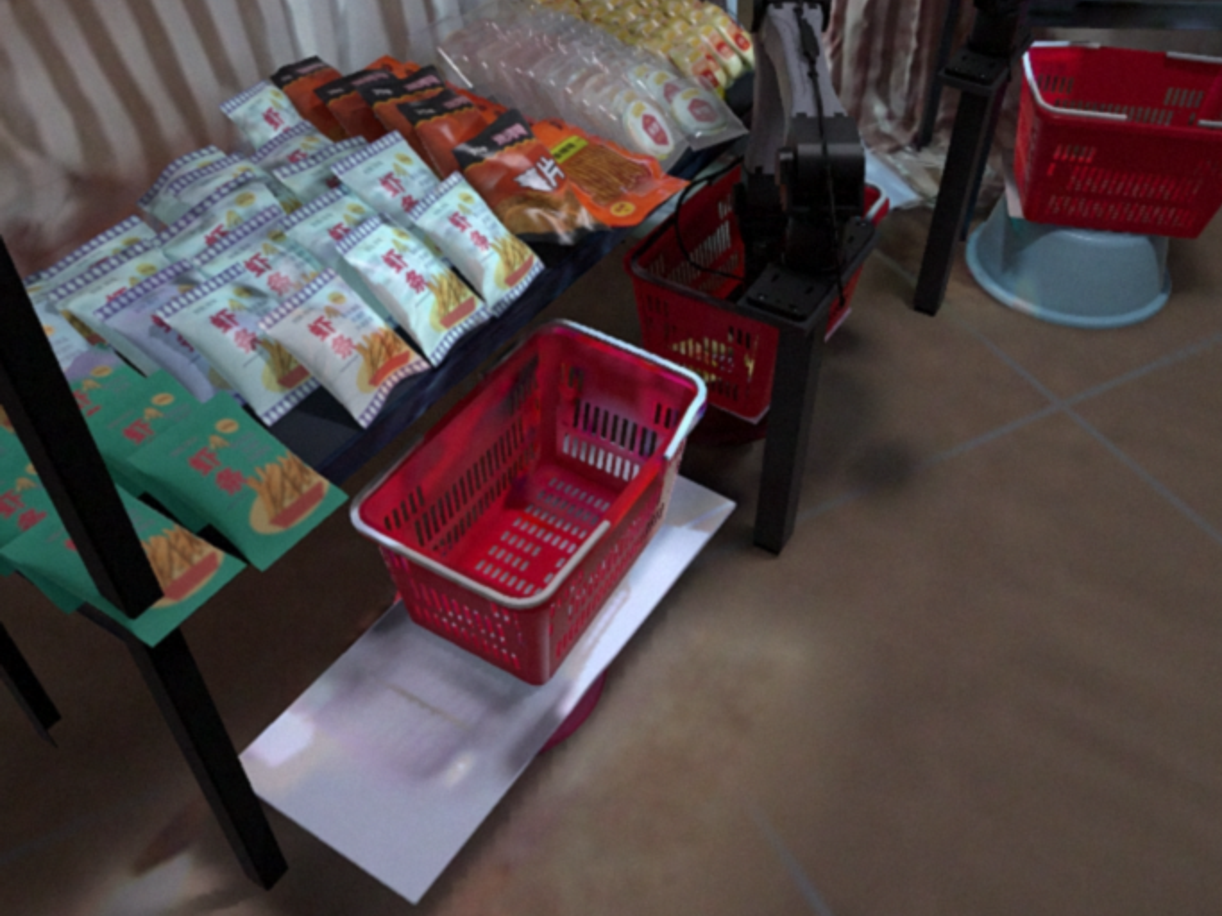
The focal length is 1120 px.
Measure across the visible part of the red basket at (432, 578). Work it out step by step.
True size ≈ 28.0 cm
Edge pixels: (442, 417), (637, 558)
Apparent size = √((637 − 442)² + (558 − 417)²) = 241 px
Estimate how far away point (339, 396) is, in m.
1.02
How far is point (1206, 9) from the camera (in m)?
1.81
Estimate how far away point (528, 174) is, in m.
1.19
